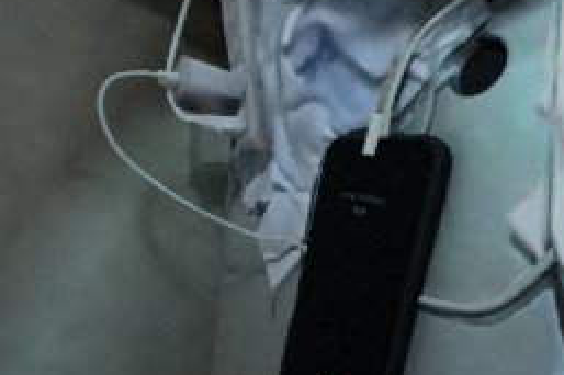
Not the length, the width: how wide is the white charger?
Answer: roughly 0.041 metres
In terms of depth, which comes first from the camera: the white charger or the black phone?
Answer: the black phone
Of the two, the white charging cable seen at column 382, row 123 and the white plug seen at column 207, row 121, which is closest to the camera?
Answer: the white charging cable
Estimate the real-world distance between the black phone seen at column 352, row 264 and the white charger seen at column 205, row 86.
Answer: roughly 0.162 metres
